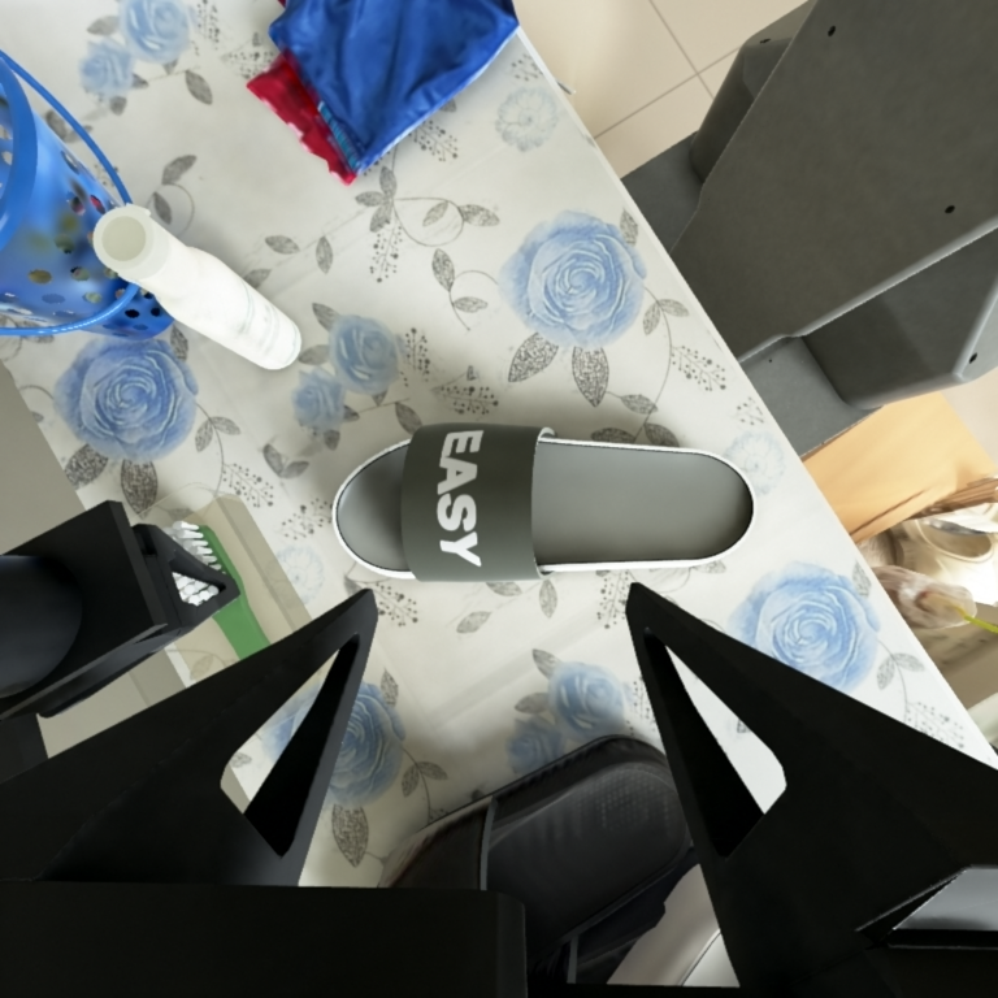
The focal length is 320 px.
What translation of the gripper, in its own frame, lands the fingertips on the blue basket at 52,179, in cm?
left 23.3 centimeters, up 15.5 centimeters, forward 13.4 centimeters
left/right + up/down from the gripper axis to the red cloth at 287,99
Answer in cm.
left 17.1 centimeters, up 24.9 centimeters
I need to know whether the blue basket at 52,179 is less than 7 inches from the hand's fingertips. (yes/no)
no
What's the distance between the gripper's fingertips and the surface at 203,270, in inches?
~9.4 inches
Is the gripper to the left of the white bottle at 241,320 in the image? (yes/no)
no
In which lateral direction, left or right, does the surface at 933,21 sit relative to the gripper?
right
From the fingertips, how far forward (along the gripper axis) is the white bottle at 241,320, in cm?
~13.9 centimeters
